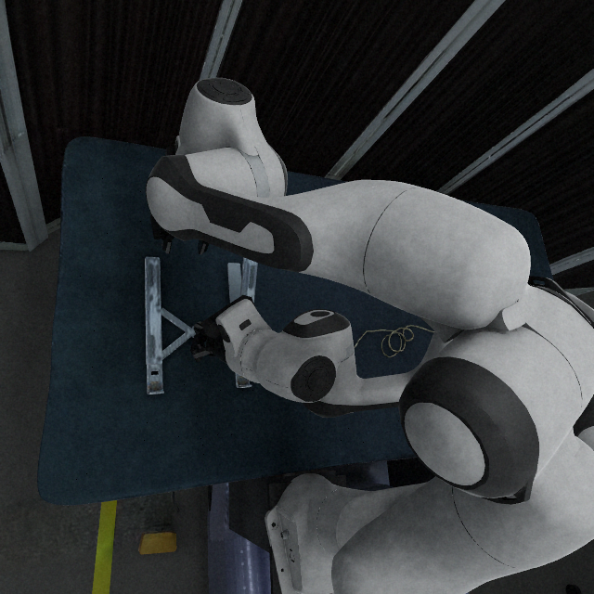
Q1. Compute the depth of the point at [178, 401] in camera coordinates.
A1. roughly 828 mm

Q2. Compare the depth of the point at [108, 402] and the point at [163, 27]; which is closer to the camera?
A2. the point at [108, 402]

Q3. For this image, determine the depth of the white folding laptop stand seen at [152, 365].
A3. roughly 823 mm

Q4. In this picture, how far from the camera is the point at [494, 407]?
A4. roughly 291 mm

Q5. Hey, which is nearer the camera, the point at [30, 91] or the point at [170, 471]?
A5. the point at [170, 471]

Q6. Estimate the camera's range to the point at [320, 539].
A6. roughly 709 mm

